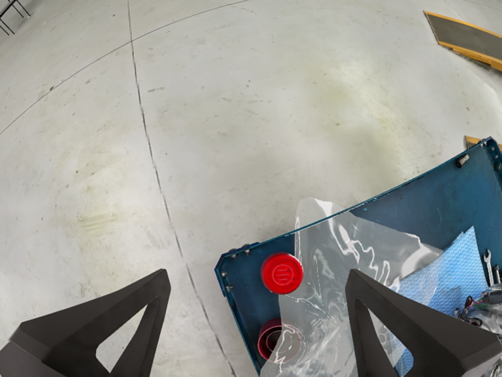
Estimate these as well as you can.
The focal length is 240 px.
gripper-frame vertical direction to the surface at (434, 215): Down
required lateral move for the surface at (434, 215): Right
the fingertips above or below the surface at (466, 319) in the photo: Above
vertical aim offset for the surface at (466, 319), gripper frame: Down by 15.7cm
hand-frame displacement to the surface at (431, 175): Right by 30.5cm; down by 2.4cm; forward by 26.3cm
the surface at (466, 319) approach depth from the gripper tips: 5.2cm
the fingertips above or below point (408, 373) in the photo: Above
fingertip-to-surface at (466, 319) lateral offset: Right by 28.8cm
